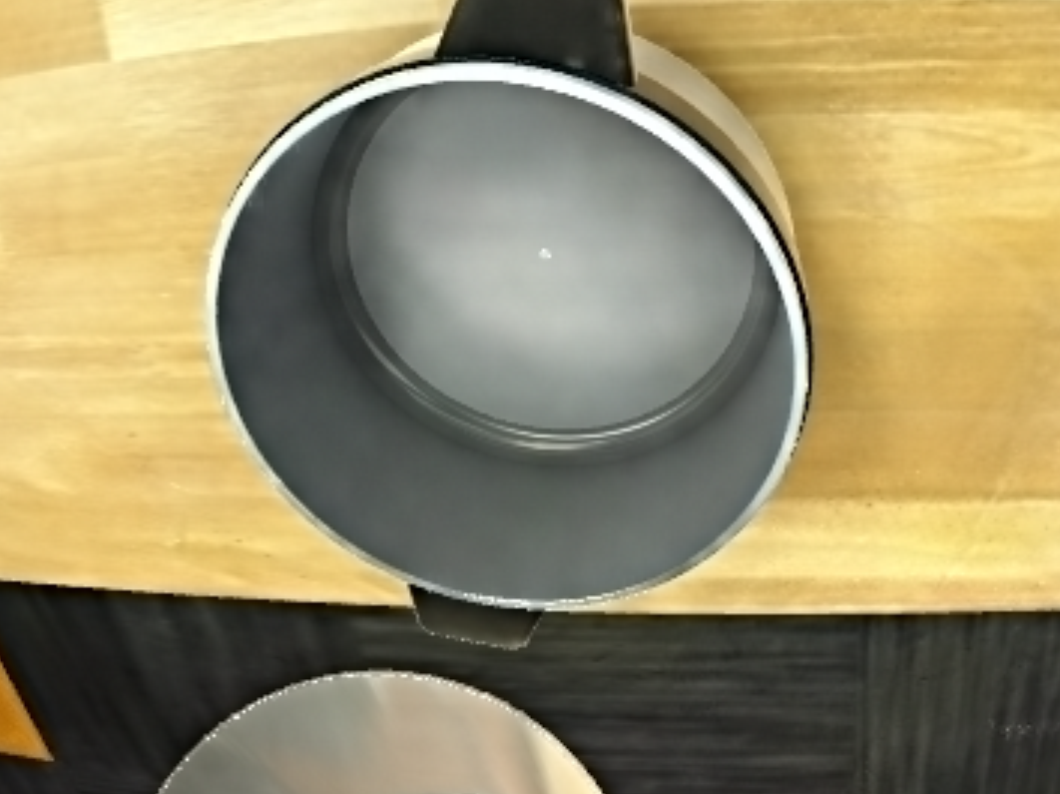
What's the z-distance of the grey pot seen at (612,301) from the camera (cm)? 28.2 cm
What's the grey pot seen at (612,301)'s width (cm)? 13.1 cm
